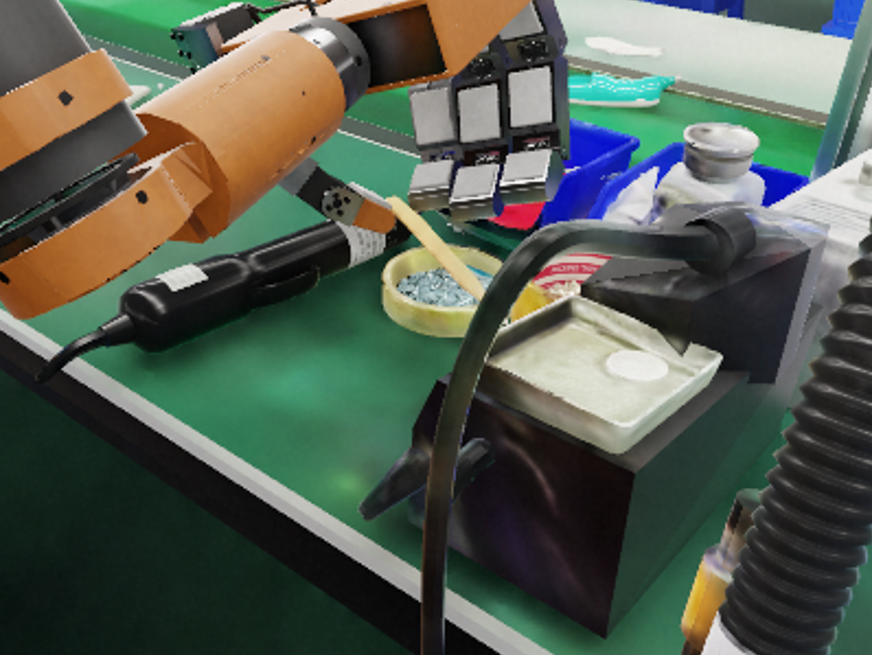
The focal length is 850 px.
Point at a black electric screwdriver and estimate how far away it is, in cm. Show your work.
Position in the image: (189, 288)
Opposite edges: (203, 259), (231, 324)
Size in pixels = √((231 - 203)² + (324 - 259)²) = 71 px
True size ≈ 4.0 cm
Depth = focal length × true size / size in pixels = 850 × 4.0 / 71 = 47.9 cm
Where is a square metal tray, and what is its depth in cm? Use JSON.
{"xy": [568, 382], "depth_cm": 31.8}
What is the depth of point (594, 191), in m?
0.601
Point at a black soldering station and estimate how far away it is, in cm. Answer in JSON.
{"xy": [522, 520], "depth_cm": 33.2}
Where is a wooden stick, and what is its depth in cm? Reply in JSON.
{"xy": [412, 222], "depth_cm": 53.2}
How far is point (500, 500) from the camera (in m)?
0.335
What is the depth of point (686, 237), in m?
0.307
